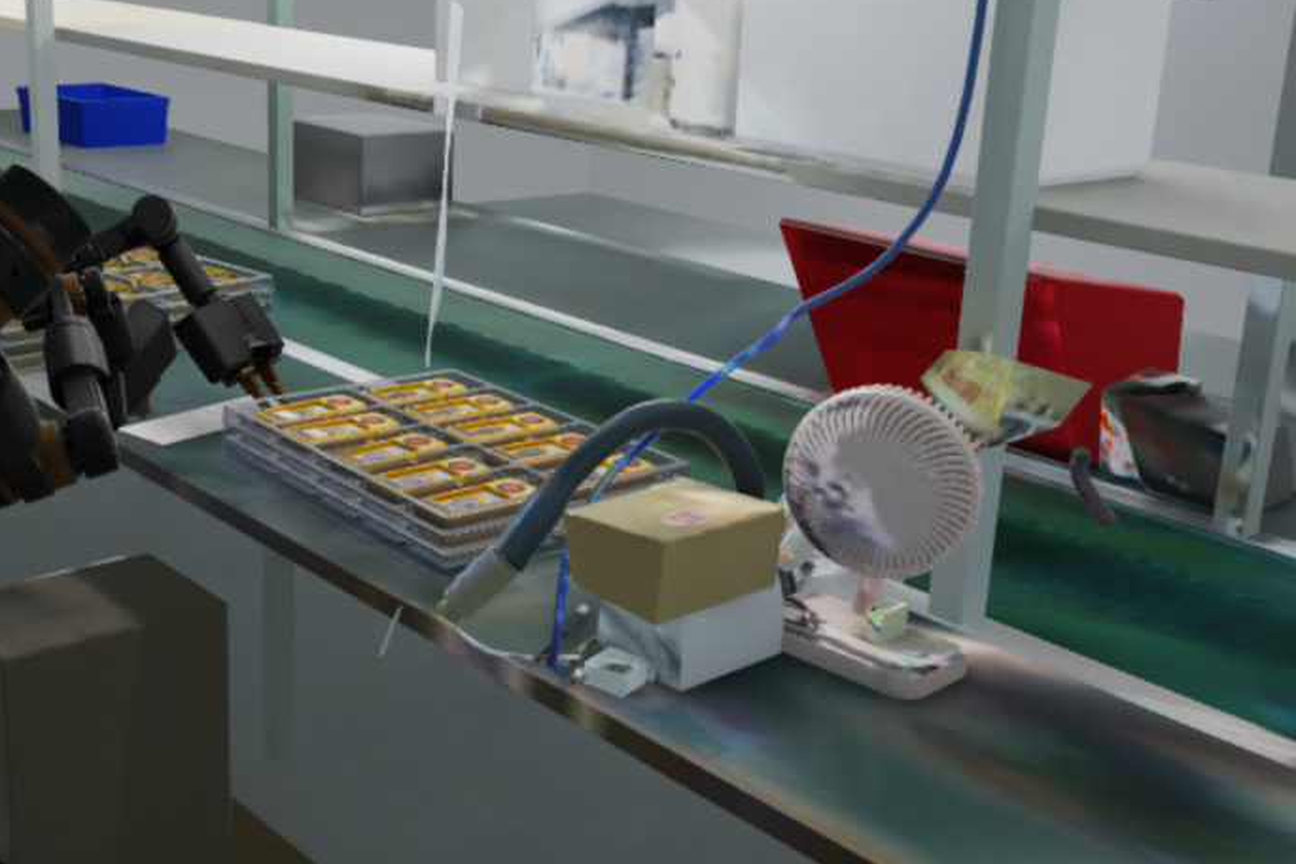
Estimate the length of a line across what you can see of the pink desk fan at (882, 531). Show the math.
Real span ~ 28.6 cm
Edges: (881, 691), (884, 385)
Span in the image = sqrt((884 - 881)**2 + (691 - 385)**2) = 306 px
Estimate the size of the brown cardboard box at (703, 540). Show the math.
Real span ~ 20.9 cm
Edges: (566, 580), (785, 517)
Span in the image = sqrt((785 - 566)**2 + (580 - 517)**2) = 228 px
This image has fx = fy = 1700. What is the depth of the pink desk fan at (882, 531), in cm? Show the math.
Distance = focal length * real span / span in the image = 1700 * 28.6 / 306 = 158.9 cm
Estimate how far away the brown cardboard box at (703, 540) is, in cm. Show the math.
Distance = focal length * real span / span in the image = 1700 * 20.9 / 228 = 155.8 cm
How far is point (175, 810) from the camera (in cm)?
224.7
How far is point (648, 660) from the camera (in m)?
1.59
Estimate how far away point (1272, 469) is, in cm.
214.5
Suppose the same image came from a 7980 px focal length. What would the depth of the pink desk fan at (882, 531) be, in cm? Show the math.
Distance = focal length * real span / span in the image = 7980 * 28.6 / 306 = 745.8 cm
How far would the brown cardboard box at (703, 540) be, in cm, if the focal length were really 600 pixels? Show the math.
Distance = focal length * real span / span in the image = 600 * 20.9 / 228 = 55.0 cm
